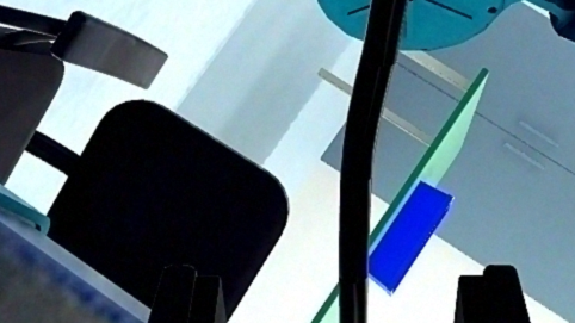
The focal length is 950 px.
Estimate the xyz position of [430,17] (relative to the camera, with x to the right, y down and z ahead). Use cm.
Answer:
(5.6, -5.6, 37.0)

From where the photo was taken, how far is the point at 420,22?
373 mm

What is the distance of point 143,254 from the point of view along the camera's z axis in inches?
62.78

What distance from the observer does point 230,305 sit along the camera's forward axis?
1.59 metres

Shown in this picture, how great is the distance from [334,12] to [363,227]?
25.9 centimetres

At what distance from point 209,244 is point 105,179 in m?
0.20

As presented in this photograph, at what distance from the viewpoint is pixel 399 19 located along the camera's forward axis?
10.7cm

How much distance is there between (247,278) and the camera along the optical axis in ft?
5.20

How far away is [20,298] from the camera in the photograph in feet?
1.45

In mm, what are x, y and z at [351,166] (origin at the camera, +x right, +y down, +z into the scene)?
(8, 1, 119)

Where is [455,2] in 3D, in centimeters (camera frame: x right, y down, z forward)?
(6.4, -6.1, 36.0)

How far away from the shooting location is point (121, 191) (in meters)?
1.59

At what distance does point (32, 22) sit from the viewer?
1074 millimetres

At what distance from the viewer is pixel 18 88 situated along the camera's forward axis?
143.9 centimetres
